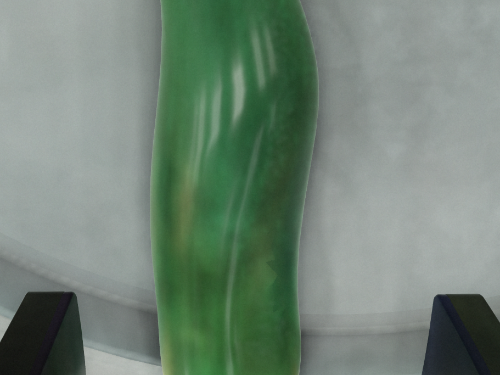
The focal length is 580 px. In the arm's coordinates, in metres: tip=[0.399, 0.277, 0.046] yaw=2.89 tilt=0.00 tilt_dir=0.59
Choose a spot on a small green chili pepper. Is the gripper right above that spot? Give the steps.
Small green chili pepper: at (236, 149)
Where the gripper would land: (249, 276)
Offset right in the picture ≈ -0.003 m
Offset up in the picture ≈ 0.027 m
Picture right, in the arm's axes = (cos(yaw), sin(yaw)) = (cos(2.89), sin(2.89)) = (-0.969, 0.249)
Picture up, in the arm's axes = (-sin(yaw), cos(yaw)) = (-0.249, -0.969)
Move = offset right × picture right + offset up × picture up = -0.003 × (-0.969, 0.249) + 0.027 × (-0.249, -0.969) = (-0.004, -0.027) m
Goal = tip + move = (0.399, 0.277) + (-0.004, -0.027) = (0.395, 0.250) m
Length of the move = √((-0.004)² + (-0.027)²) = 0.027 m
Lined up (within 0.02 m)? 0.027 ≥ 0.02, so no
